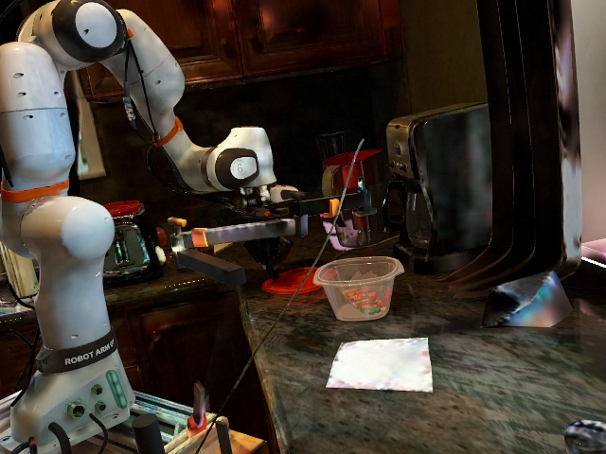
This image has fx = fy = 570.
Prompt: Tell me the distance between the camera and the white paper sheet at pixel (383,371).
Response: About 34.4 inches.

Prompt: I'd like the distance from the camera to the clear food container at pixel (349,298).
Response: Its depth is about 41.8 inches.

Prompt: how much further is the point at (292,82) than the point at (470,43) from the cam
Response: It's 28.6 inches deeper.

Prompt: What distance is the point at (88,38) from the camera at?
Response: About 35.4 inches.

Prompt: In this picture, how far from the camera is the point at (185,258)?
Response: Its depth is about 31.4 inches.

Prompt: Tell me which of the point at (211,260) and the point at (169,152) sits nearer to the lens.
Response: I'd say the point at (211,260).

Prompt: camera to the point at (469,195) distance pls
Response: Its depth is about 49.3 inches.

